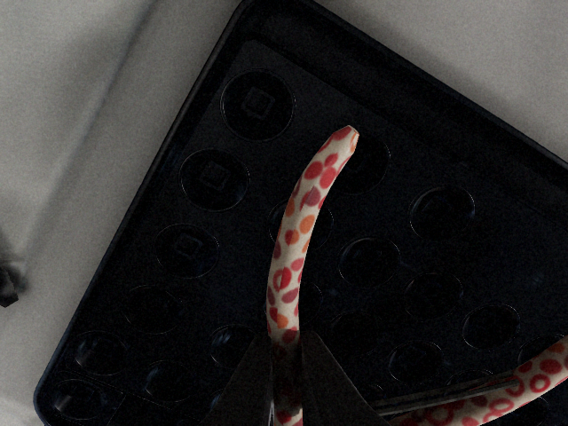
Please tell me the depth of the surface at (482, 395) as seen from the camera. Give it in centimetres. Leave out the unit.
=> 12.0
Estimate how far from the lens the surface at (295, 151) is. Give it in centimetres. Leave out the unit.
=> 11.4
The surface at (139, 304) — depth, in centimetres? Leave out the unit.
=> 13.5
